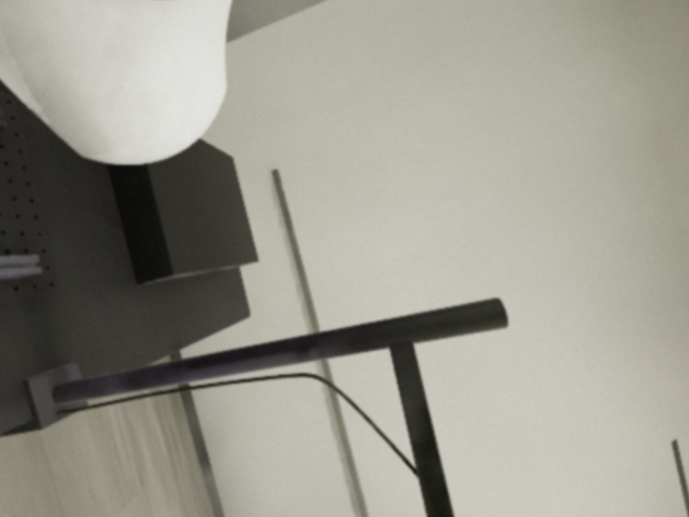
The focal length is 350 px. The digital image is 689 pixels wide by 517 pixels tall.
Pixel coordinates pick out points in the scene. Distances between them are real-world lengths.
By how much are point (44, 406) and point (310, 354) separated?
0.369 m

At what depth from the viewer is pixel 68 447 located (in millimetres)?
1109

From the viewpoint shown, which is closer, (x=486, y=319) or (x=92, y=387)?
(x=486, y=319)

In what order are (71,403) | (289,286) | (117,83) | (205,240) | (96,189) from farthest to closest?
1. (289,286)
2. (205,240)
3. (96,189)
4. (71,403)
5. (117,83)

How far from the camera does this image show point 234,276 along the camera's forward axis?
109.9cm

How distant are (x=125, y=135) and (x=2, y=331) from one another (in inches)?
16.98

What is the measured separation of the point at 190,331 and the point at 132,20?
2.576ft

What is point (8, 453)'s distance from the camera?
3.032 ft

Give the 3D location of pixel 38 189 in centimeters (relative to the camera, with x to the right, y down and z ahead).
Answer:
(-47.9, -10.7, 47.7)

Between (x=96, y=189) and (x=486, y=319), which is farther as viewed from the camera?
(x=96, y=189)

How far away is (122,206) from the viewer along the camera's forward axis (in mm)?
637

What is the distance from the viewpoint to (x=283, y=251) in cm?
165.8

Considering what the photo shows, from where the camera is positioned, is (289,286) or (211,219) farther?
(289,286)

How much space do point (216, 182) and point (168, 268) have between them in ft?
1.228

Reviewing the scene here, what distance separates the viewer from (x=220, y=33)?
0.507 feet

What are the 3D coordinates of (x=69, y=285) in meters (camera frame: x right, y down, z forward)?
(-0.440, 0.042, 0.494)

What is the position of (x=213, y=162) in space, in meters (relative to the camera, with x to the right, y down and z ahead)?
(-0.381, -0.270, 0.938)

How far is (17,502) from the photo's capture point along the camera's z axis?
920mm

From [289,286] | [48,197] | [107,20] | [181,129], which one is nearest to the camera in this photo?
[107,20]

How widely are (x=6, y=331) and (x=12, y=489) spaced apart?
982 mm

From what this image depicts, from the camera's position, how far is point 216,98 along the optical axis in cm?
18.0

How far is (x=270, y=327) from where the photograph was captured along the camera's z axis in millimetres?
1700
